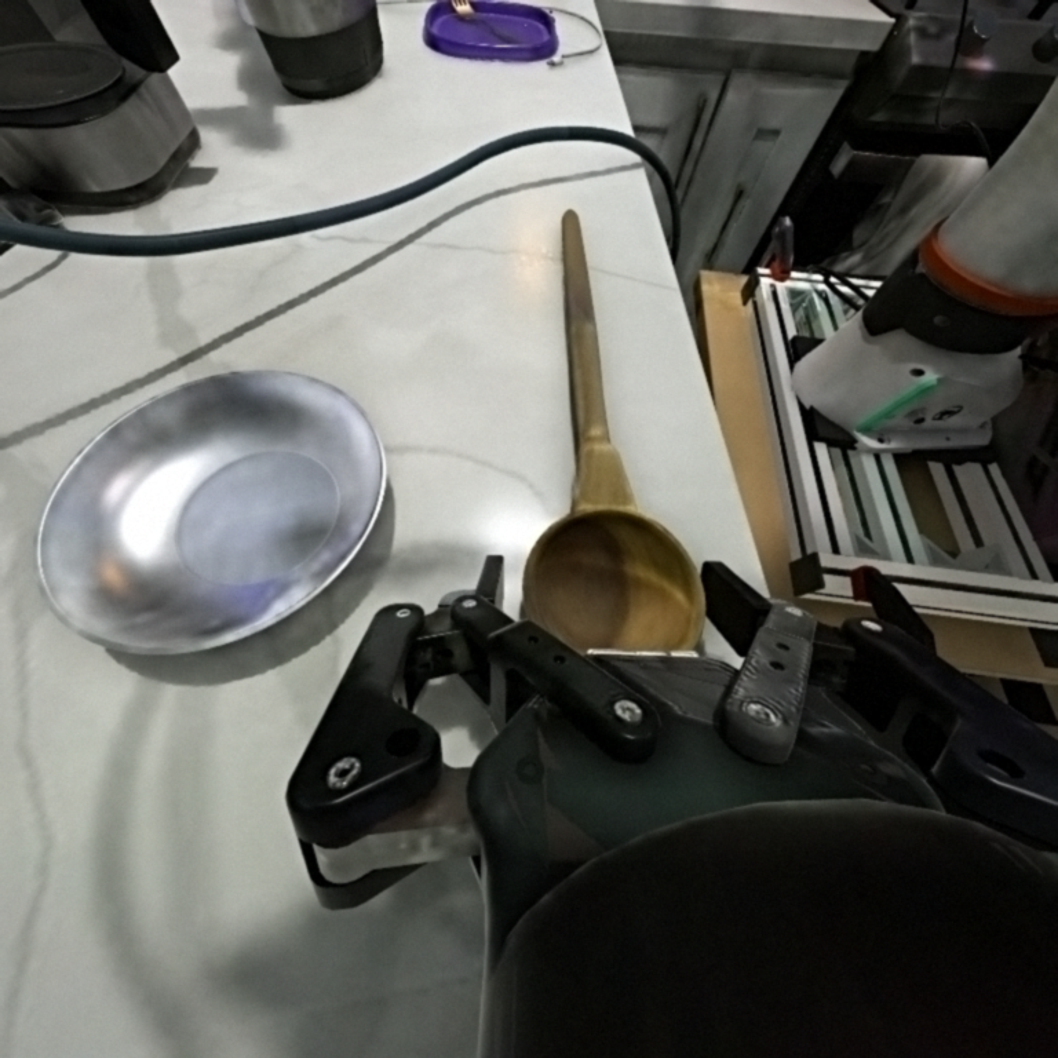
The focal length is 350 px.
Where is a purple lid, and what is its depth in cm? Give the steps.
Position in the image: (449, 43)
Edge pixels: (423, 30), (556, 30)
Size in the image = 556 − 423 = 133 px
Physical size ≈ 16.5 cm
Distance from the camera = focal length × physical size ÷ size in the image = 350 × 16.5 ÷ 133 = 43.4 cm
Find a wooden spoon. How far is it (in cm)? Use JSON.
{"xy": [568, 580], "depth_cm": 16.5}
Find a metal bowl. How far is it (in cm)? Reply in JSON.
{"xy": [273, 518], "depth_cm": 17.5}
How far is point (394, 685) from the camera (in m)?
0.08
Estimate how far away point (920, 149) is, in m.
0.68
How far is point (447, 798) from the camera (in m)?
0.06
